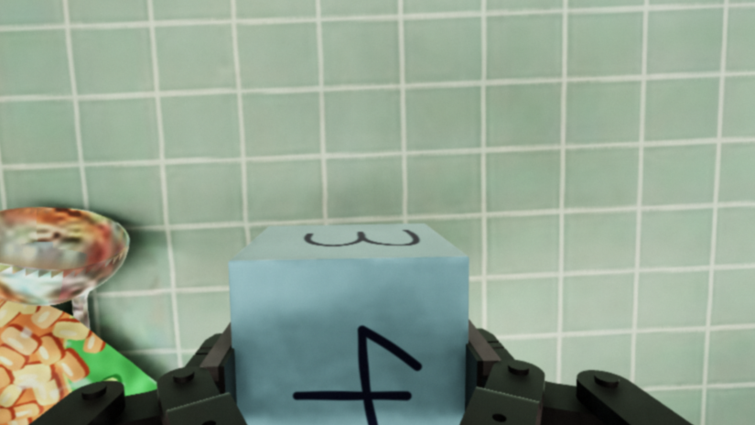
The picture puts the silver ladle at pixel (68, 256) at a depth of 0.240 meters.
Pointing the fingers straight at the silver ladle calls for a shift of 0.160 meters left and 0.010 meters up.
